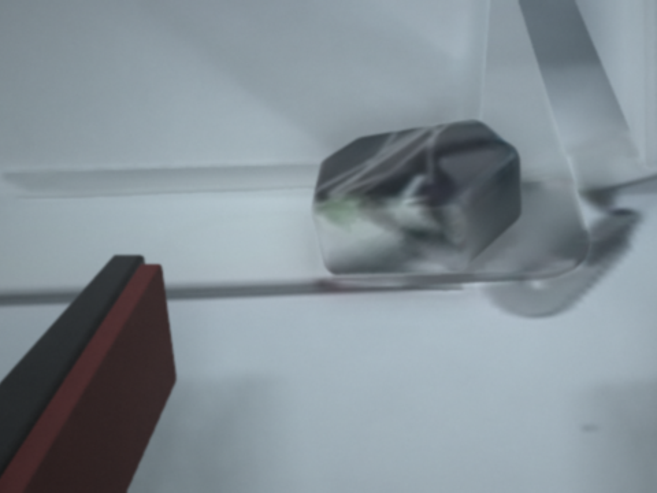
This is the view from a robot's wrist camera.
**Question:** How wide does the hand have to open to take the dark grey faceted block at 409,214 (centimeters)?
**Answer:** 4.6 centimeters

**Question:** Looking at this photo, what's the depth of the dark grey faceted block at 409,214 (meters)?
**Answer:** 0.178 meters

